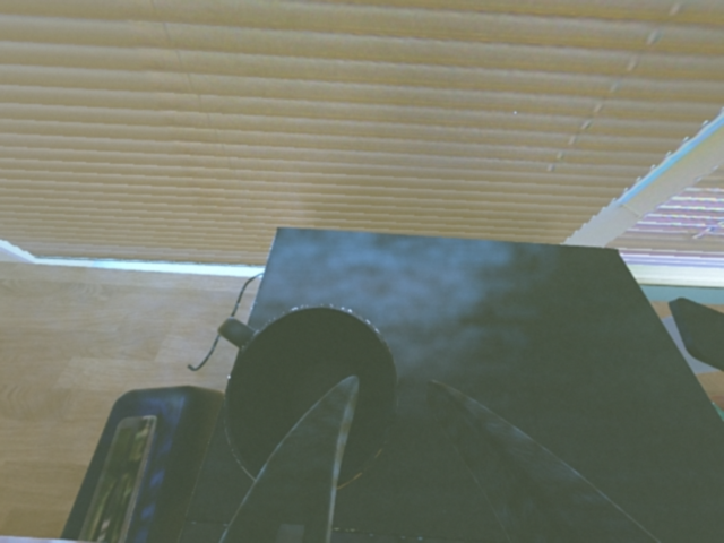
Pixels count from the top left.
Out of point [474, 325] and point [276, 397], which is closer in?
point [276, 397]
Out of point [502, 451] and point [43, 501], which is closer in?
point [502, 451]
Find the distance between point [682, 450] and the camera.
approximately 193 millimetres
